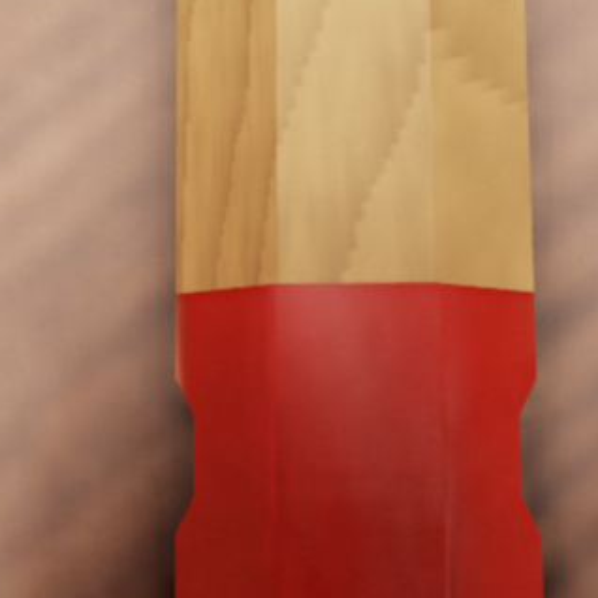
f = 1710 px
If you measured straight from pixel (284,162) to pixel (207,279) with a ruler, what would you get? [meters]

0.008

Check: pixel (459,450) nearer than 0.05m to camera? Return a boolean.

false

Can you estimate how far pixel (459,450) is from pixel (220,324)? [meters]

0.014

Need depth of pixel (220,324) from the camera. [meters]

0.094

